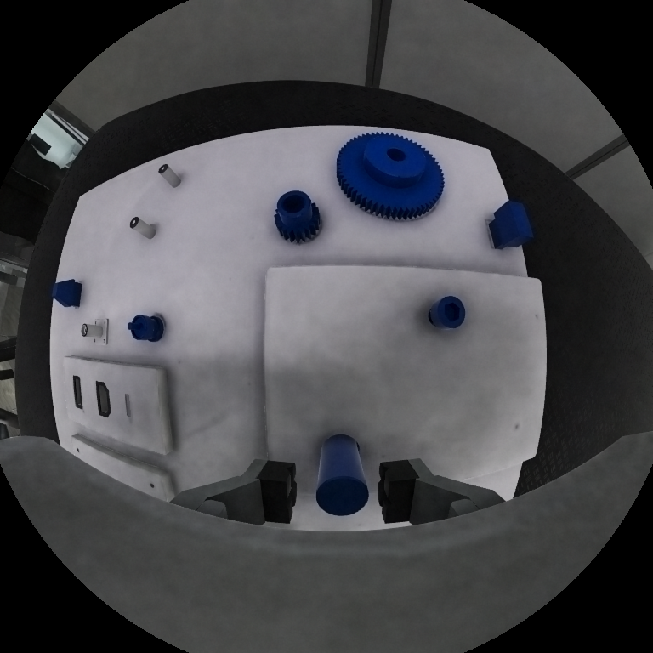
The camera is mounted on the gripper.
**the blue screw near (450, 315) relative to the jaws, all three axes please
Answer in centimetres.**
Right: 4.6 centimeters, up: 6.2 centimeters, forward: 0.7 centimeters.

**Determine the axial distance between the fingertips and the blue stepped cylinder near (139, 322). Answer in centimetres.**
Approximately 1.5 centimeters.

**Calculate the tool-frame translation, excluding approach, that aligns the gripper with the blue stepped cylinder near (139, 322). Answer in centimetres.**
Left: 10.4 centimeters, up: 6.1 centimeters.

